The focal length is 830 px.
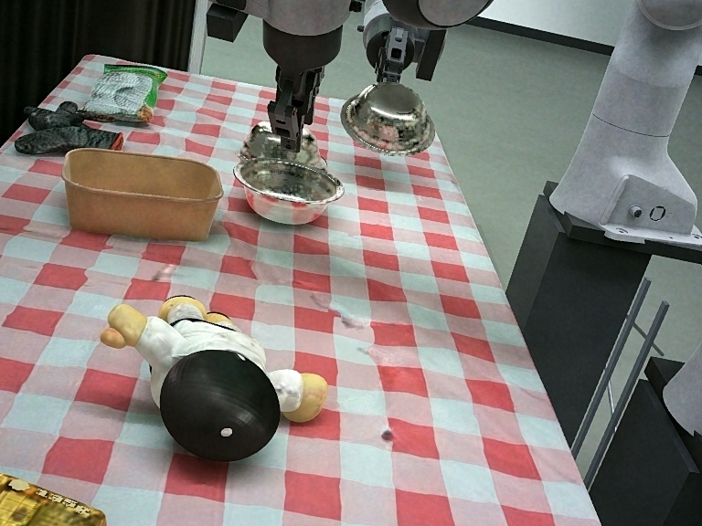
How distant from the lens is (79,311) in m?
0.729

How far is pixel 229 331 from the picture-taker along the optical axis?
25.18 inches

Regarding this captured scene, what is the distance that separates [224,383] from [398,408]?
0.629 ft

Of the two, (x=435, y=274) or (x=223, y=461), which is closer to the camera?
(x=223, y=461)

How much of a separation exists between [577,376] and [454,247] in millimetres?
382

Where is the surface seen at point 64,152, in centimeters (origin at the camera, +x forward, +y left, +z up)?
(103.3, 35.5, 13.7)

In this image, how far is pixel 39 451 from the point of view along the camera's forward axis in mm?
561

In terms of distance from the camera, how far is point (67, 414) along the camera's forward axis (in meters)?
0.603

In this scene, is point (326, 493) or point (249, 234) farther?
point (249, 234)

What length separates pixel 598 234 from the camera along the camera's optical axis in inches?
45.20

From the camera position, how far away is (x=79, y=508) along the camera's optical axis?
1.556 feet

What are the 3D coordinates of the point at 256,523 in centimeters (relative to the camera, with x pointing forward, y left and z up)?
(55.0, 6.2, -17.2)

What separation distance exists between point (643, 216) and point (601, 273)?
97 millimetres

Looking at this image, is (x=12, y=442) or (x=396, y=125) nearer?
(x=12, y=442)

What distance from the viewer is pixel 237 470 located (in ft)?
1.940

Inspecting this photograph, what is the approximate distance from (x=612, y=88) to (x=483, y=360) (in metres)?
0.513

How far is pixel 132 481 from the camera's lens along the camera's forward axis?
56.0 centimetres
